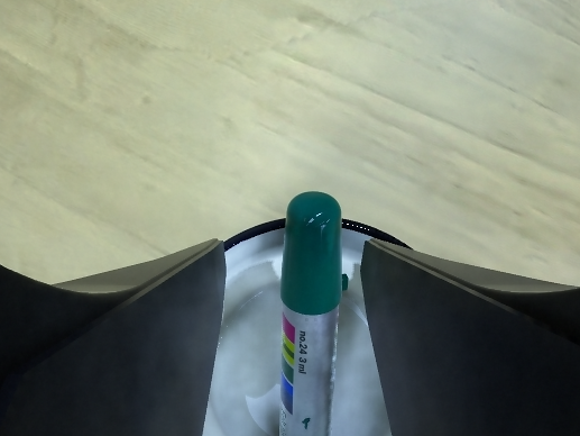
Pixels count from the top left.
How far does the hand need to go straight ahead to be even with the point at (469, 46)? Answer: That'd be 16.7 centimeters.
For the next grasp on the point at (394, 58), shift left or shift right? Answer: Easy: right.
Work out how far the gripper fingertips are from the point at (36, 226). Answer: My estimate: 16.6 centimeters.
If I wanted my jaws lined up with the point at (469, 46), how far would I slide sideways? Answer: Probably 9.5 centimeters to the right.
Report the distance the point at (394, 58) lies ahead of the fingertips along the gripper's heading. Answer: About 16.1 centimeters.
